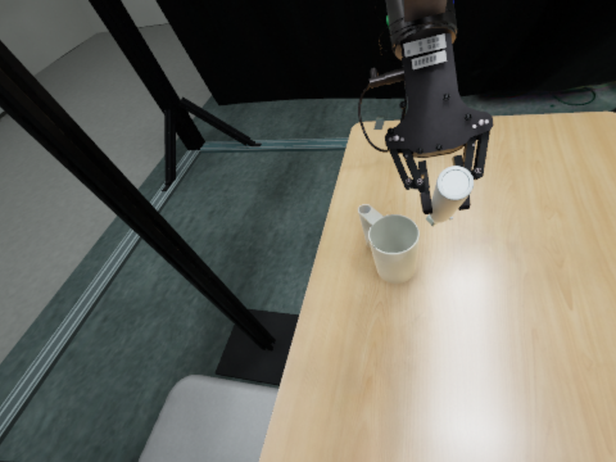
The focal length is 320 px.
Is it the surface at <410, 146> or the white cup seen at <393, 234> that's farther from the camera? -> Of the surface at <410, 146> and the white cup seen at <393, 234>, the one farther from the camera is the white cup seen at <393, 234>.
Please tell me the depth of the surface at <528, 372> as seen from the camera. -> The image puts the surface at <528, 372> at a depth of 395 mm.
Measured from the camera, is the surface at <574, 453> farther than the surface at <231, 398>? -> no
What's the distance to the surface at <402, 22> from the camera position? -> The surface at <402, 22> appears at a camera distance of 264 mm.
